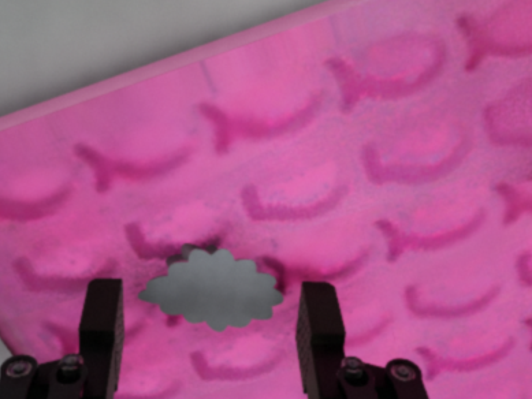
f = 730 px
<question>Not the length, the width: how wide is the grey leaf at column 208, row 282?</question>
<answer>~3.0 cm</answer>
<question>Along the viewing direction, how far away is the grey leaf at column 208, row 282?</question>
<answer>~18.0 cm</answer>
